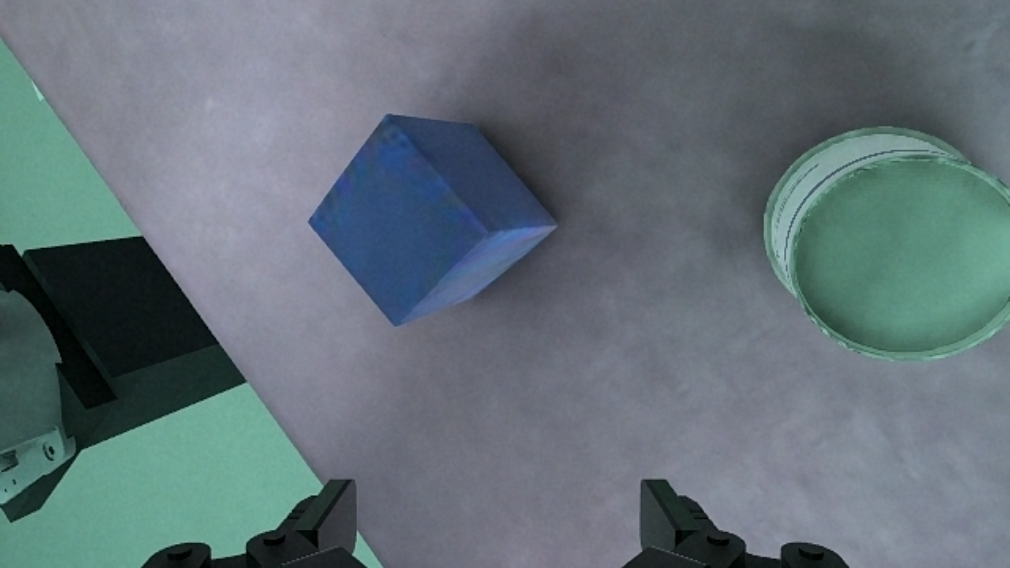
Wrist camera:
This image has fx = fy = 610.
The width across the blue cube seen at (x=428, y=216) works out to 9.6 cm.
